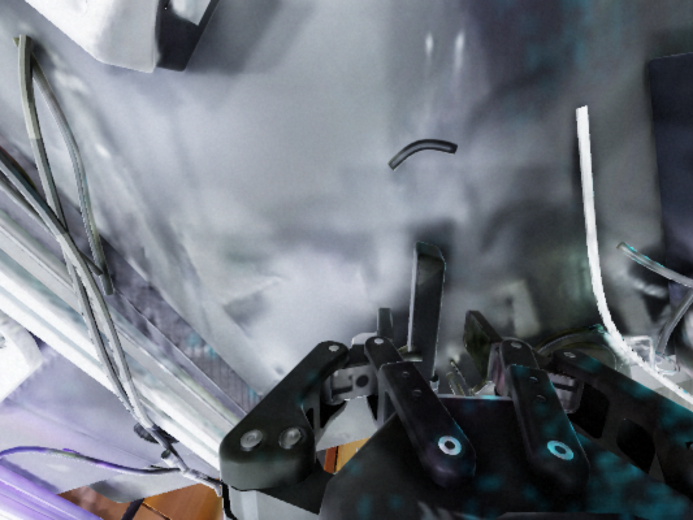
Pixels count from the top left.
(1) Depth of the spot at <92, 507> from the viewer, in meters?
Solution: ~0.460 meters.
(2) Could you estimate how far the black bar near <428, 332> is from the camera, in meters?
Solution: ~0.187 meters.
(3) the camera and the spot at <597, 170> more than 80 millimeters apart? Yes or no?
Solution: Yes.
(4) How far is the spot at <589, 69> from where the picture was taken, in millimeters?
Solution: ~132 millimeters.
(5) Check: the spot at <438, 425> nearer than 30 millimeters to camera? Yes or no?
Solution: No.
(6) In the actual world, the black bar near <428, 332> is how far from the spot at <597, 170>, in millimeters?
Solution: ~135 millimeters.
